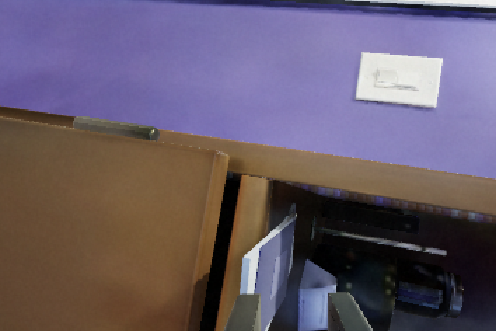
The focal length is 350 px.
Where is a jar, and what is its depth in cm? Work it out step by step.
Position in the image: (442, 299)
Opposite edges: (421, 316), (432, 263)
Size in pixels = √((432 - 421)² + (316 - 263)²) = 54 px
Physical size ≈ 6.4 cm
Depth = focal length · physical size / size in pixels = 350 · 6.4 / 54 = 41.5 cm
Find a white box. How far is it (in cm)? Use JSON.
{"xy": [311, 319], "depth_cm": 37.7}
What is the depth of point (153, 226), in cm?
16.0
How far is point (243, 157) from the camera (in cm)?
17.2
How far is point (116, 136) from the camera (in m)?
0.17
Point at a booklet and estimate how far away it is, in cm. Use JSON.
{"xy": [264, 264], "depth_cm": 14.9}
